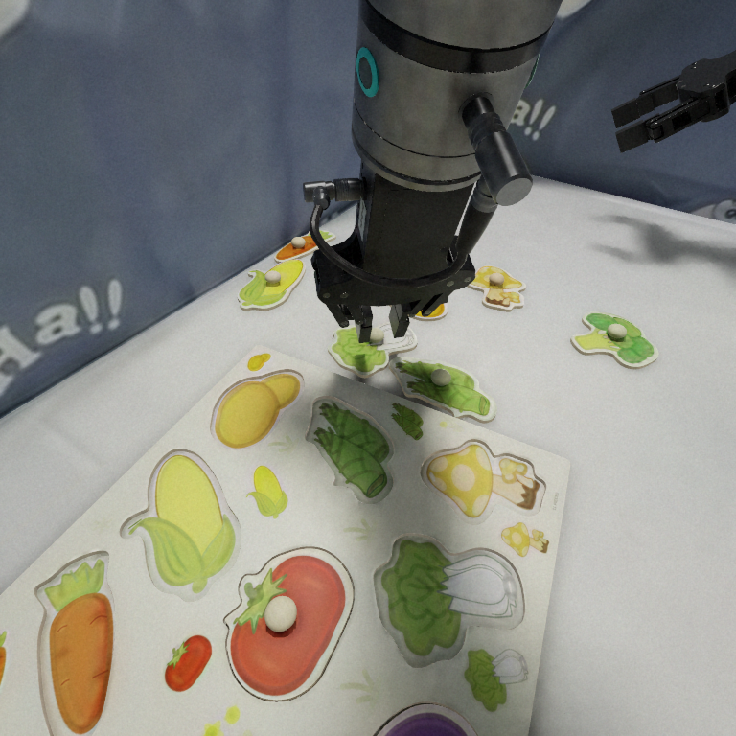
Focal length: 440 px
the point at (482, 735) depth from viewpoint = 6.5in
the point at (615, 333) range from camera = 13.2in
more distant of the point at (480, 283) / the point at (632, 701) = the point at (480, 283)
